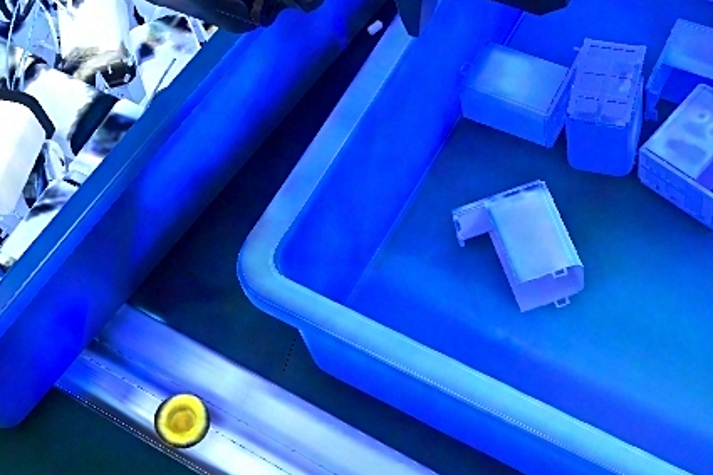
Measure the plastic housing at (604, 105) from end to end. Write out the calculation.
True size ≈ 5.4 cm
Edges: (595, 172), (614, 42)
Apparent size = √((614 − 595)² + (172 − 42)²) = 131 px
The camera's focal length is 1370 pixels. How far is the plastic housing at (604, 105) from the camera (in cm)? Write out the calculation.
Depth = focal length × true size / apparent size = 1370 × 5.4 / 131 = 56.5 cm
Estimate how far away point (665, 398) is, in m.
0.505
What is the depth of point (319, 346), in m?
0.509
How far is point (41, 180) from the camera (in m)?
0.556
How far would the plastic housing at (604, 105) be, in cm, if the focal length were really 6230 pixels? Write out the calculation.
Depth = focal length × true size / apparent size = 6230 × 5.4 / 131 = 256.8 cm
